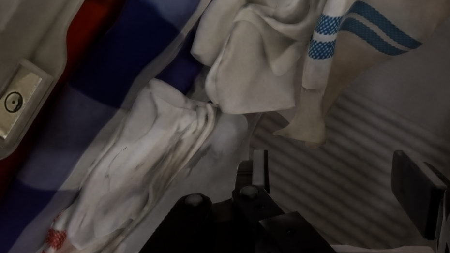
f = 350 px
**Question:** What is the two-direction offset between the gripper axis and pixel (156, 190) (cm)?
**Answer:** 9.9cm to the left and 3.9cm down to line up with pixel (156, 190).

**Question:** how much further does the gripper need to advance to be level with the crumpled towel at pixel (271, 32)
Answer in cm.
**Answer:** 8.7cm more.

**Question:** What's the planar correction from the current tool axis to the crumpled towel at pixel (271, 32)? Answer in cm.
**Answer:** The alignment correction needed for the crumpled towel at pixel (271, 32) in the gripper frame is 2.4cm to the left and 5.9cm up.

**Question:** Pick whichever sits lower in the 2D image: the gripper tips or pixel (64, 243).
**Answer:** Pixel (64, 243) is lower in the 2D image.

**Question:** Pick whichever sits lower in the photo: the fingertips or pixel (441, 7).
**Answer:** The fingertips are lower in the photo.

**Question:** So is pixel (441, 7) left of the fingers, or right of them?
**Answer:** right

